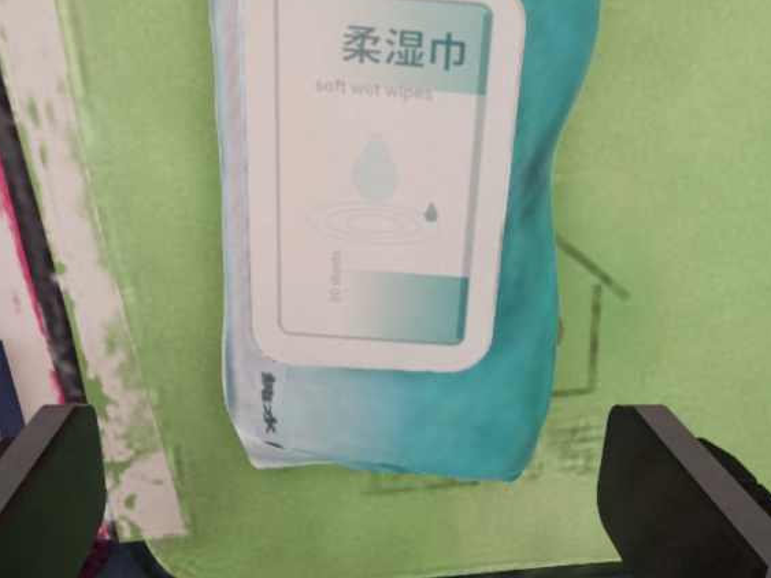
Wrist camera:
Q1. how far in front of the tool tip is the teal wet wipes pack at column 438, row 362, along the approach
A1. 7.0 centimetres.

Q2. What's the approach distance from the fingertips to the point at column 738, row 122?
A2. 11.3 centimetres.

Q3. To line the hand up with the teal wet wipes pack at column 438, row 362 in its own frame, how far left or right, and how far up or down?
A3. 2.7 centimetres to the right, 2.0 centimetres down.

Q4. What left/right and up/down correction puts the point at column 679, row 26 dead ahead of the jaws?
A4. 9.8 centimetres to the right, 6.7 centimetres up.

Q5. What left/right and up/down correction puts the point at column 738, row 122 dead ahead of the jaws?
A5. 12.1 centimetres to the right, 4.0 centimetres up.

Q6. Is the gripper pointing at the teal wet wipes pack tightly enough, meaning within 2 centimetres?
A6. No.

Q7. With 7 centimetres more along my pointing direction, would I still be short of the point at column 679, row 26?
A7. Yes.

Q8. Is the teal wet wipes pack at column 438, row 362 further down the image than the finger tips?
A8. No.

